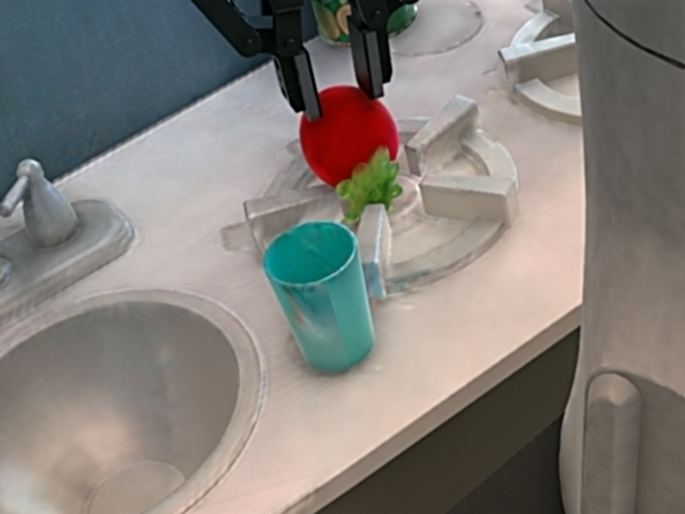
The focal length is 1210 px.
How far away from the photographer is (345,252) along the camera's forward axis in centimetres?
51.9

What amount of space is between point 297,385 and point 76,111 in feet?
0.90

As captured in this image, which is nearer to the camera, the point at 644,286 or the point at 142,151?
the point at 644,286

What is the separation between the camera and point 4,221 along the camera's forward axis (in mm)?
670

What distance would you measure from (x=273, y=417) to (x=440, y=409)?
2.80 inches

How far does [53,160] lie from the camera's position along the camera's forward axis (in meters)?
0.72

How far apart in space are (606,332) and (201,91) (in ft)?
1.88

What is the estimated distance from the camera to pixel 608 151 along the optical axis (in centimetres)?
20.4

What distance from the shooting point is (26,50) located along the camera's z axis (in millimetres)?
679

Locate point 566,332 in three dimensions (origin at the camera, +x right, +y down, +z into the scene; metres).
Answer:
(0.098, 0.033, 0.529)

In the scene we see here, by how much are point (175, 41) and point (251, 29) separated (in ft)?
0.69

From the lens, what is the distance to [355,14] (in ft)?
1.83

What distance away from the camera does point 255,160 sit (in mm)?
661

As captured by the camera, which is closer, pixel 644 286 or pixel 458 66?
pixel 644 286

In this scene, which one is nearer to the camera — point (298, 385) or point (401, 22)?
point (298, 385)

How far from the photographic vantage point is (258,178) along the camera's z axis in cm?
64.7

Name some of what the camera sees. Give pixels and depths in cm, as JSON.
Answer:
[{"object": "red toy strawberry", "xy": [369, 132], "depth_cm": 56.9}, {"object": "tap handle", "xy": [49, 218], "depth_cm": 61.7}, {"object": "teal cup", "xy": [337, 319], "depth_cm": 50.4}]

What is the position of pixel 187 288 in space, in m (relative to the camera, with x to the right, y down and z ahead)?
(-0.076, 0.015, 0.591)
